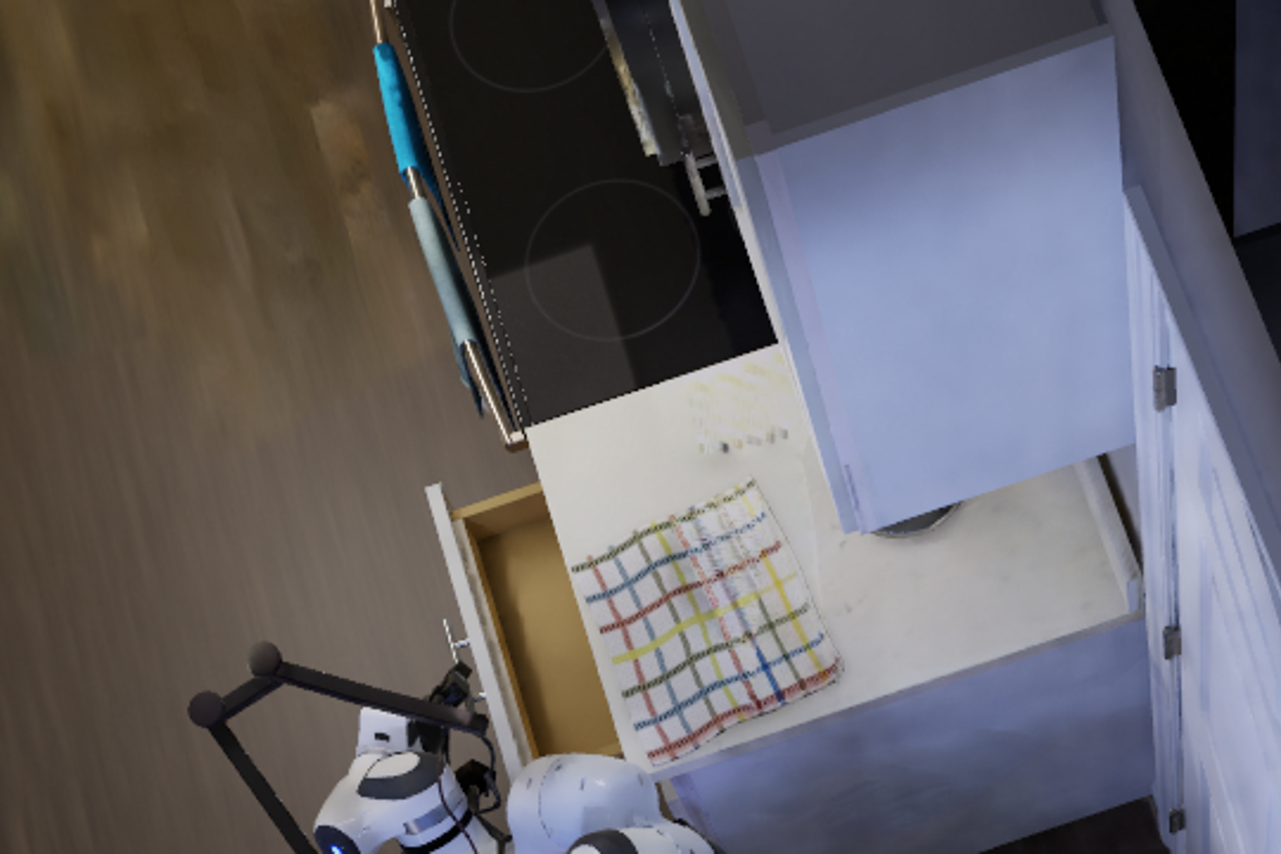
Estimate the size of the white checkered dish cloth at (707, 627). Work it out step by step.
True size ≈ 28.5 cm
Edges: (655, 519), (751, 718)
Apparent size = sqrt((751 - 655)^2 + (718 - 519)^2) = 221 px
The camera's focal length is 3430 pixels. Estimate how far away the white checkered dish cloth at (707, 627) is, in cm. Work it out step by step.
Distance = focal length * true size / apparent size = 3430 * 28.5 / 221 = 442.3 cm
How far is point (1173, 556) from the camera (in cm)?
375.8
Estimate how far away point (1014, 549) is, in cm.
416.8
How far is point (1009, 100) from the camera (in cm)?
290.1
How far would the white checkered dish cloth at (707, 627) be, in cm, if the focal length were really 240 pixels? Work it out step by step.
Distance = focal length * true size / apparent size = 240 * 28.5 / 221 = 31.0 cm
